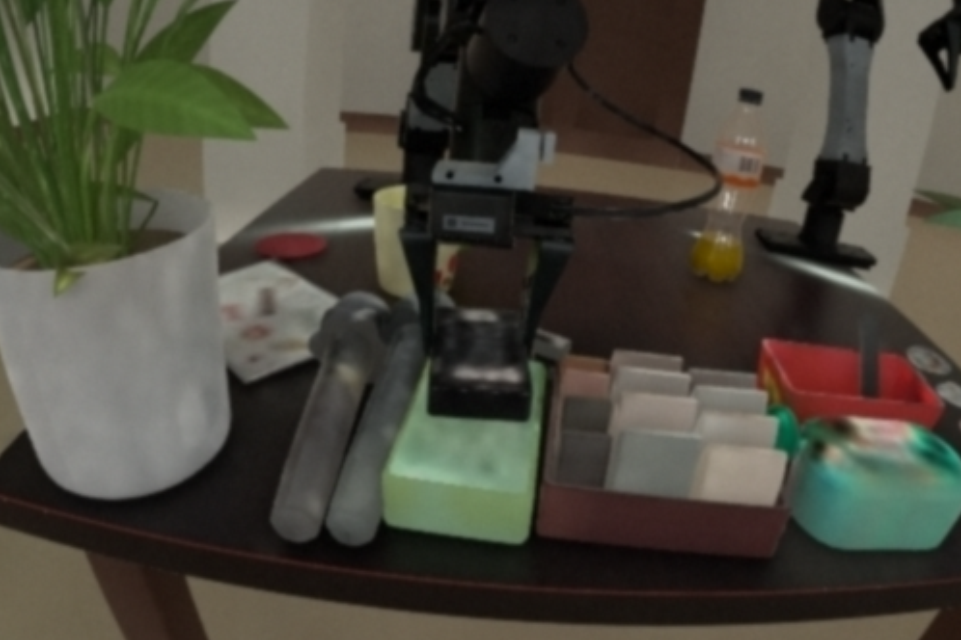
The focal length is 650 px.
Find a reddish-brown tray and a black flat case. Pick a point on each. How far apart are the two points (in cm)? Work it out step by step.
Reddish-brown tray: at (564, 500), depth ~ 35.3 cm
Black flat case: at (479, 376), depth ~ 35.9 cm
Offset in the image plane ~ 8.3 cm
Depth offset = 35.9 - 35.3 = 0.6 cm
Straight-line distance = sqrt(offset in the image plane**2 + depth offset**2) = sqrt(8.3**2 + 0.6**2) = 8.3 cm
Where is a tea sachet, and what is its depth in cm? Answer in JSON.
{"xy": [734, 469], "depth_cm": 34.9}
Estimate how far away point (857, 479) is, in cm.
36.6
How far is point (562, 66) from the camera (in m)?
0.326
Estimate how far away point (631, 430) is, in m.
0.347
